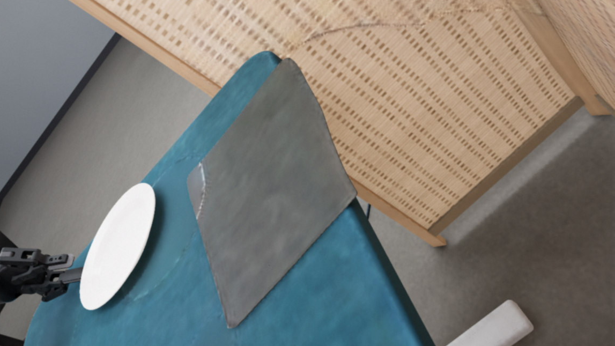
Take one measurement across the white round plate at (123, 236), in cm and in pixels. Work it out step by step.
True size ≈ 20.2 cm
Edges: (86, 308), (148, 184)
Apparent size = sqrt((148 - 86)^2 + (308 - 184)^2) = 139 px
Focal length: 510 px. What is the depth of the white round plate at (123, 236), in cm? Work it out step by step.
Distance = focal length * true size / apparent size = 510 * 20.2 / 139 = 74.1 cm
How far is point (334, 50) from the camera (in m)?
0.882
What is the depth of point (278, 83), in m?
0.664
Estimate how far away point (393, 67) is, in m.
0.929
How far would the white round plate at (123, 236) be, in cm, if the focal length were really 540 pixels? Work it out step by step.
Distance = focal length * true size / apparent size = 540 * 20.2 / 139 = 78.5 cm
